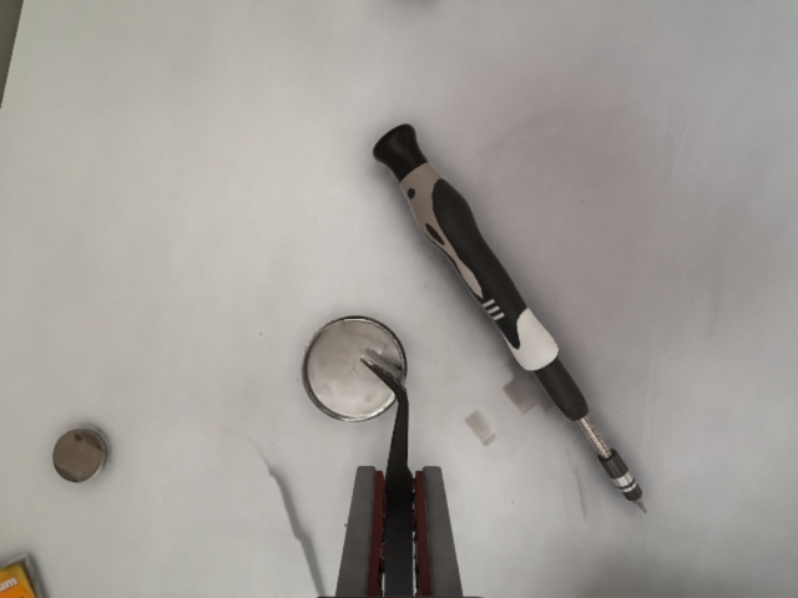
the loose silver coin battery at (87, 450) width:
21 millimeters
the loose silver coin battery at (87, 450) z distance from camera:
162 millimeters
